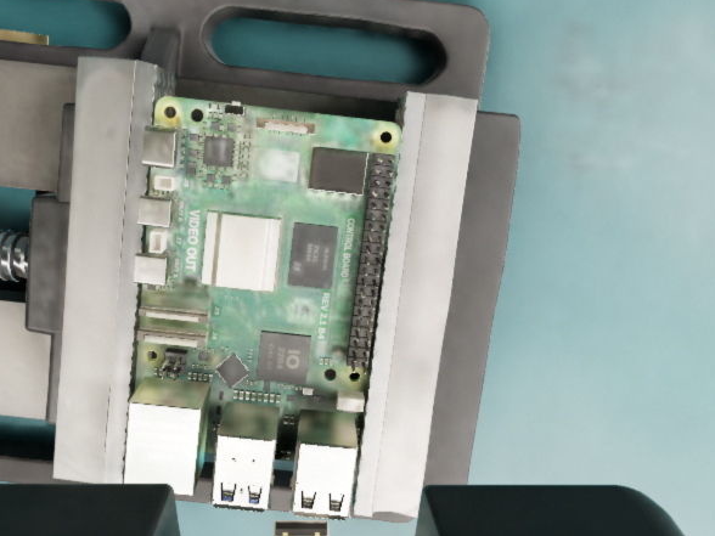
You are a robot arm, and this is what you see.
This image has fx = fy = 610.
Depth estimate for the surface at (394, 365), please. Measure in centimeters. Roughly is fine. Leave out the unit.
Answer:
15
Looking at this photo, would you say the green circuit board seen at (279, 300) is nearer to the camera than the surface at (709, 147)?
Answer:
yes
Tell me how far into the scene the surface at (73, 426) sits, measured from the camera. Measure in centimeters. Roughly is fine. Leave out the unit.
Answer:
15
At what distance from the camera does the surface at (134, 322) appear, in centimeters? Roughly is fine. Leave out the unit.
Answer:
14
Say the depth of the surface at (3, 6). Measure in centimeters. Roughly is fine. Leave out the unit.
Answer:
18
Where along the depth axis is the surface at (281, 391), counting from the camera, in centimeters? Roughly is fine. Leave out the unit.
Answer:
15
